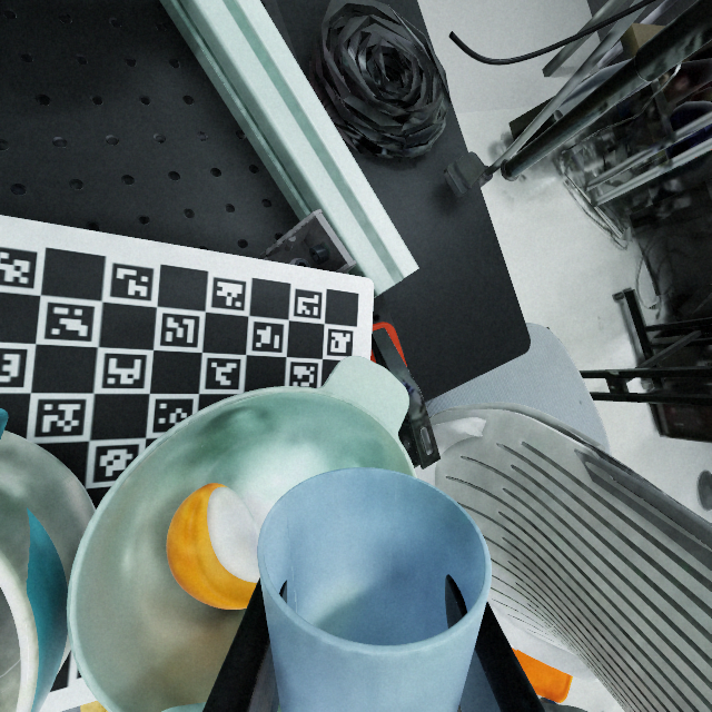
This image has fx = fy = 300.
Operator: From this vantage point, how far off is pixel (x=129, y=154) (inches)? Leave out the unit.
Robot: 7.2
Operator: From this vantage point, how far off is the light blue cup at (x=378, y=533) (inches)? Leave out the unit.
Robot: 3.5
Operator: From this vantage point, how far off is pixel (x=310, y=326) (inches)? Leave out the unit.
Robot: 6.5
